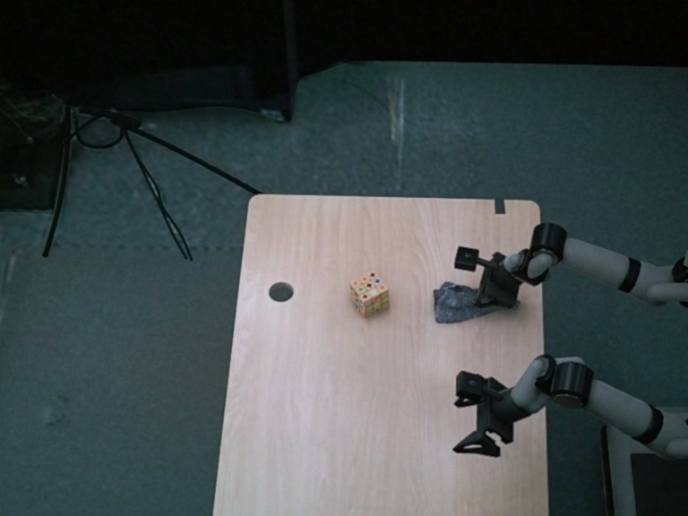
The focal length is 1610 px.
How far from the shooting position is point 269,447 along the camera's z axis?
117.48 inches

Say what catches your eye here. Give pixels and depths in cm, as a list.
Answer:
- grey cloth (457, 303): 313.5 cm
- wooden puzzle cube (365, 290): 312.8 cm

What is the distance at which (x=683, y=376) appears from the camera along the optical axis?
386.6 cm

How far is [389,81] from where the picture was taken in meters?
4.497

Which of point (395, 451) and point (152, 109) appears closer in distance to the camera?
point (395, 451)

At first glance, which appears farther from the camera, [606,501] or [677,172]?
[677,172]

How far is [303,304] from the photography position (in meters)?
3.184

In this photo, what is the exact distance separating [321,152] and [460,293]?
1.291 meters

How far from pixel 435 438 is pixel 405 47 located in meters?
1.772

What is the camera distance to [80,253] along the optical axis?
4.151 m

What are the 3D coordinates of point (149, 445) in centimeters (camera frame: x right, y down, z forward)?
(-45.7, 44.1, 379.1)

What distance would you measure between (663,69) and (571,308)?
0.880 metres

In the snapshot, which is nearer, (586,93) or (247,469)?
(247,469)

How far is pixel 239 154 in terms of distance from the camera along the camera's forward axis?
434.5 centimetres

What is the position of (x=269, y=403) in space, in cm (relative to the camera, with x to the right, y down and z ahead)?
(-14.1, 27.4, 304.3)

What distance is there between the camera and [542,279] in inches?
116.96

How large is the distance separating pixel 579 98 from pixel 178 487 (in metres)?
1.583

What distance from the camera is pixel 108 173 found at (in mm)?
4318
